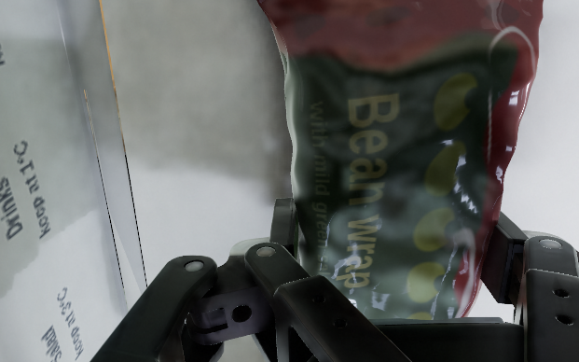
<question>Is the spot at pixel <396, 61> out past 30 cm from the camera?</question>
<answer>No</answer>
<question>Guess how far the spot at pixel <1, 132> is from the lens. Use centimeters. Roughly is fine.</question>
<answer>13 cm</answer>
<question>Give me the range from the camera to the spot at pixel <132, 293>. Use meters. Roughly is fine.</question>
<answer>0.20 m</answer>
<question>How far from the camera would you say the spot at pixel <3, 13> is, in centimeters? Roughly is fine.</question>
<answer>13 cm</answer>
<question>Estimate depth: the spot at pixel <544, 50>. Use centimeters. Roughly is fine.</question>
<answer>15 cm</answer>
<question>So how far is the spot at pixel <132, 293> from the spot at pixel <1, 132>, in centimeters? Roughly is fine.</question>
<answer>10 cm</answer>
